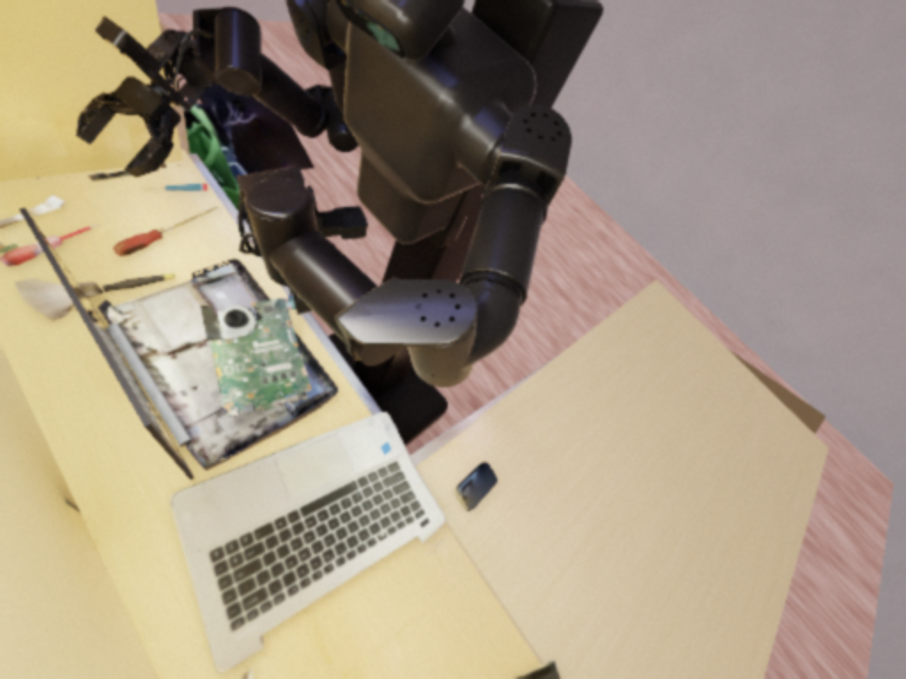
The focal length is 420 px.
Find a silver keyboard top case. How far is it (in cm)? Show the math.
Position in the image: (335, 485)
Edges: (256, 460), (330, 592)
Size in the image = √((330 − 256)² + (592 − 460)²) = 151 px
True size ≈ 22.9 cm
Distance from the camera = focal length × true size / size in the image = 420 × 22.9 / 151 = 63.7 cm
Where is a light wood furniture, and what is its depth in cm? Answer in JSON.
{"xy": [423, 451], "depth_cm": 79.0}
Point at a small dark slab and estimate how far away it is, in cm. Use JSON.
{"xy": [487, 481], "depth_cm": 78.3}
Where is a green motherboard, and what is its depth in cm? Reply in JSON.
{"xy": [262, 356], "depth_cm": 72.4}
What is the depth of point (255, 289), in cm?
84.0
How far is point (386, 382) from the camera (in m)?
1.614
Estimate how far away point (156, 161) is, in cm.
74.6
